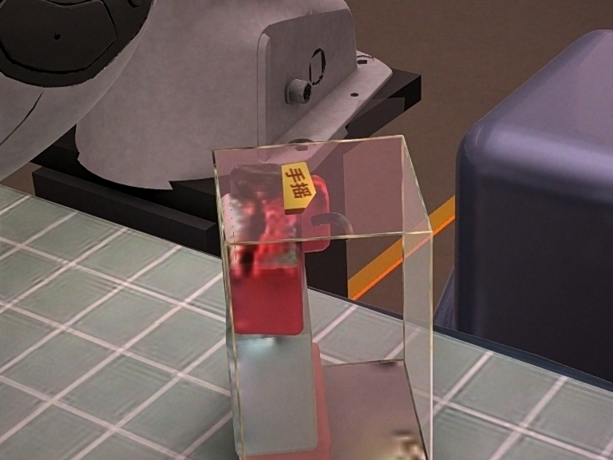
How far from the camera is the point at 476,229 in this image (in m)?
0.821

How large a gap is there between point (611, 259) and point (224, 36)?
0.837ft

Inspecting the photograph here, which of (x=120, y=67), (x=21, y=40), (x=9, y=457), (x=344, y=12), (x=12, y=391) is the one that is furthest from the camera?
(x=344, y=12)

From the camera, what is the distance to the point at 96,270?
734 mm

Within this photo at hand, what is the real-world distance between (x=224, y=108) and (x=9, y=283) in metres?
0.157

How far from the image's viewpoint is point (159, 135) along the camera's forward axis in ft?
2.552

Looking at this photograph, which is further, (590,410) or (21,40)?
(590,410)

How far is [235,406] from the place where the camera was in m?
0.554

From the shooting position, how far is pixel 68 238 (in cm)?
76.5

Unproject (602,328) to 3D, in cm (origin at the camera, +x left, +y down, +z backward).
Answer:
(-17.6, 5.9, -80.0)

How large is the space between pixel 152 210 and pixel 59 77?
0.465 meters

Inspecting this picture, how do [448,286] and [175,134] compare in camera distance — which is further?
[448,286]

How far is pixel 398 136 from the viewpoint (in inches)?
23.11

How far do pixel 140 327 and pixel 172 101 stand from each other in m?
0.151

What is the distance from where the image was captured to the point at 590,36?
912 millimetres

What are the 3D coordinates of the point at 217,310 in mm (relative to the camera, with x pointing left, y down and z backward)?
(46, 41, -694)

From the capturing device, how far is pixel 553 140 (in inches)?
30.81
